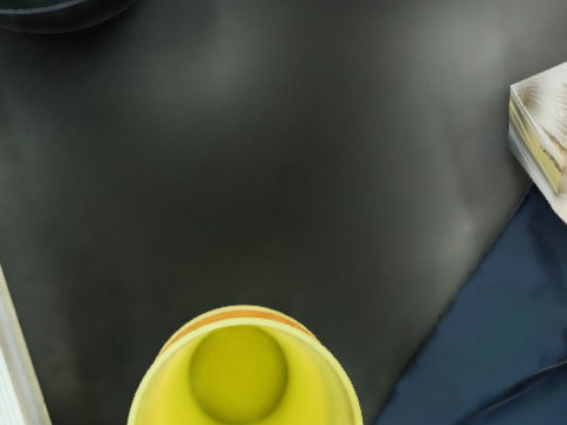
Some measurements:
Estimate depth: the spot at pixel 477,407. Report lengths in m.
0.270

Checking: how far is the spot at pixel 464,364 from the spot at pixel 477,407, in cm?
2.4

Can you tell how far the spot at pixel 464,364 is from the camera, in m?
0.275

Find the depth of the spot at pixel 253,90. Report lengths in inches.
11.2

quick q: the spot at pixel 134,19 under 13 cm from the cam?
No.

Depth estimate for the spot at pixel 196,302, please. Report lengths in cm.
26.7

